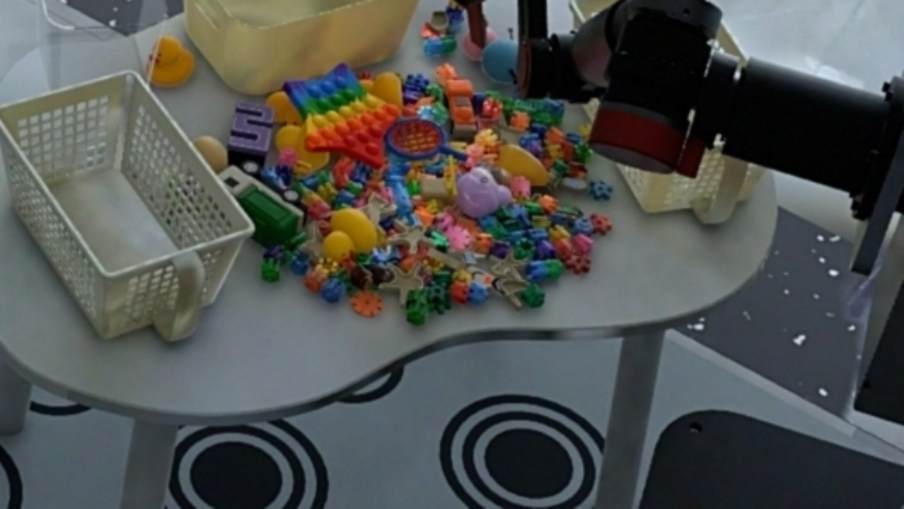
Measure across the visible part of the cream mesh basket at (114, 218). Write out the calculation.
True span ≈ 16.9 cm
Edge pixels: (44, 253), (196, 149)
Span in pixels = √((196 - 44)² + (253 - 149)²) = 184 px
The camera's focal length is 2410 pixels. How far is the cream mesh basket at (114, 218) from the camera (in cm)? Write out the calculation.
Distance = focal length · true span / span in pixels = 2410 · 16.9 / 184 = 221.4 cm
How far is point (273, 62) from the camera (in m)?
2.431
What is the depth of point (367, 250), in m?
2.283
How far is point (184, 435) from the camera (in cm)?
271.2
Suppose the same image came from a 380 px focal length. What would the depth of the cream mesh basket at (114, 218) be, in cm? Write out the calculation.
Distance = focal length · true span / span in pixels = 380 · 16.9 / 184 = 34.9 cm
